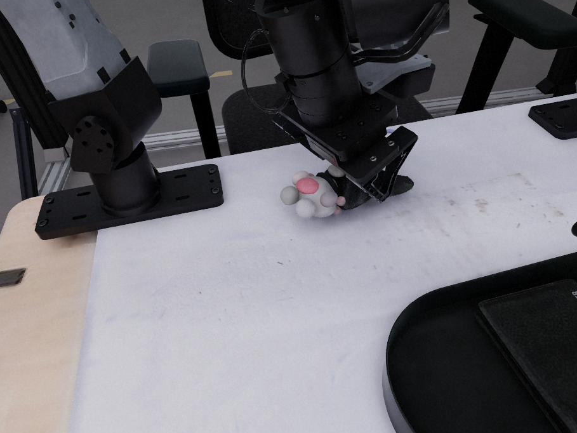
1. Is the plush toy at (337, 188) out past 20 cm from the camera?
Yes
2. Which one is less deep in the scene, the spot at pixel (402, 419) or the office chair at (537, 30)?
The spot at pixel (402, 419)
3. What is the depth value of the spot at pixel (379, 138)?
35.2 cm
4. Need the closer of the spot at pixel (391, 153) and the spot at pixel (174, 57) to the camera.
The spot at pixel (391, 153)
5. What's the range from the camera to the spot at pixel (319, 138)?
35.1 cm
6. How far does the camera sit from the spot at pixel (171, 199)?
46.3 cm
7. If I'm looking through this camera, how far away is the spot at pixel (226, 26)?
99.4 cm
